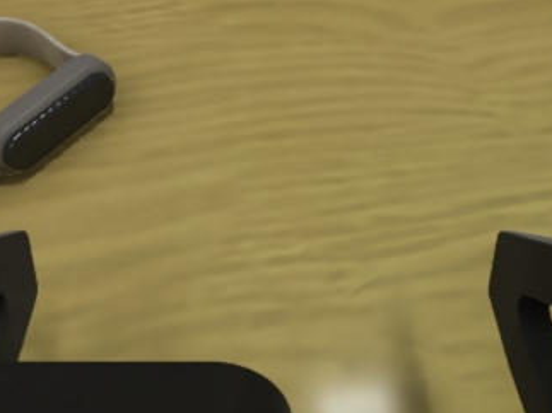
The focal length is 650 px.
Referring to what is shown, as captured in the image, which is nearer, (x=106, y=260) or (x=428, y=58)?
(x=106, y=260)

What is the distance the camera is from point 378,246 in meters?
0.192

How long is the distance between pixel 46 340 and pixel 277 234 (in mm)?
71

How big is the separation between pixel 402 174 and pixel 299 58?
0.060 metres

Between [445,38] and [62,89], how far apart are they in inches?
5.34

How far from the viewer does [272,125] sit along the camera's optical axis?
21.7 centimetres

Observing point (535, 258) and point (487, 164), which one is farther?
point (487, 164)

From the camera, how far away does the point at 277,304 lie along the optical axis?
0.181 meters

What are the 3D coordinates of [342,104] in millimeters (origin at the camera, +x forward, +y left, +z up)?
(222, -23, 34)

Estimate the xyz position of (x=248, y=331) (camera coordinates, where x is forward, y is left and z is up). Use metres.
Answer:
(0.177, 0.007, -0.034)

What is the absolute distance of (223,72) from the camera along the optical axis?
9.03 inches

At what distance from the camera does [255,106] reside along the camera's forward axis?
221 millimetres

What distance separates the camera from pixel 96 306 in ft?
0.592

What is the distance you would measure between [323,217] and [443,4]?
107 mm

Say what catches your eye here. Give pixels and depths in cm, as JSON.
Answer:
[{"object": "grey band watch", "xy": [82, 94], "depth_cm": 20.2}]

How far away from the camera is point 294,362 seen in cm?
17.2

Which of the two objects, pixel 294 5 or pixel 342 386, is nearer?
pixel 342 386

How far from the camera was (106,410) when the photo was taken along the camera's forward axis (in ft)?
0.142
